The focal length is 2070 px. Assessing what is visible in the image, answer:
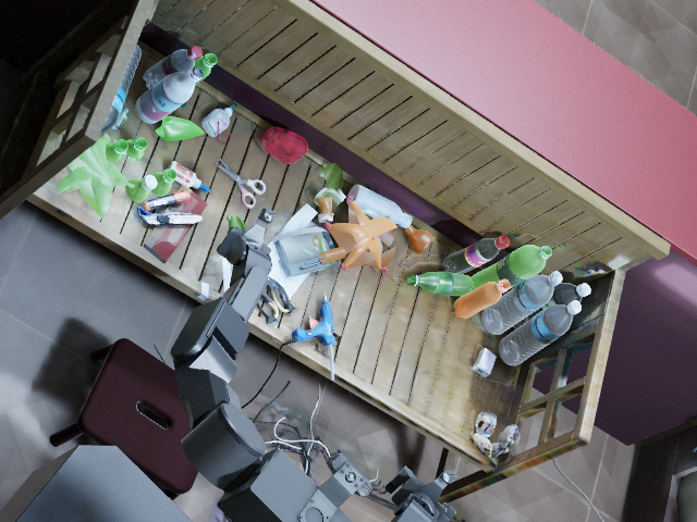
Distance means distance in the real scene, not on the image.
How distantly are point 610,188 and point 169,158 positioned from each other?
3.232 feet

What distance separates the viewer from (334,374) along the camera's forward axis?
455.9 cm

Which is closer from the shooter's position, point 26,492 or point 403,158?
point 26,492

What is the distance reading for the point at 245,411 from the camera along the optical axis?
481.9cm

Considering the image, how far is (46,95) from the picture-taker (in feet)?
15.768

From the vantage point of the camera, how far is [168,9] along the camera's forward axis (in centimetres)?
437.6

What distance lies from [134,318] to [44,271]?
0.240 metres

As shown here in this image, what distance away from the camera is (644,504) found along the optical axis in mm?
5320

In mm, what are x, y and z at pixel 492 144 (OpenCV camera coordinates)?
(311, -252, 4468)

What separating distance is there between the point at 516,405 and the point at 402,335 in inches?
12.94

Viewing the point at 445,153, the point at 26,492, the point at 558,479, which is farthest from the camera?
the point at 558,479

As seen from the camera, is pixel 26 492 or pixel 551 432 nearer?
pixel 26 492

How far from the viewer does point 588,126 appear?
15.303 ft

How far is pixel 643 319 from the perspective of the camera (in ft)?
16.353

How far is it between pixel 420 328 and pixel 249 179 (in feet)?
1.738

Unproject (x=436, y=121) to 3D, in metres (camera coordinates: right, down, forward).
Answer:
(0.188, -0.301, 4.460)

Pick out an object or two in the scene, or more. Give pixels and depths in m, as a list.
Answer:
- water bottle (543, 321): 4.721 m
- blue hot glue gun (325, 325): 4.547 m
- plastic bottle (167, 99): 4.396 m
- green cut bottle (88, 170): 4.290 m

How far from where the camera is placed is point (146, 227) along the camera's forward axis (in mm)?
4400
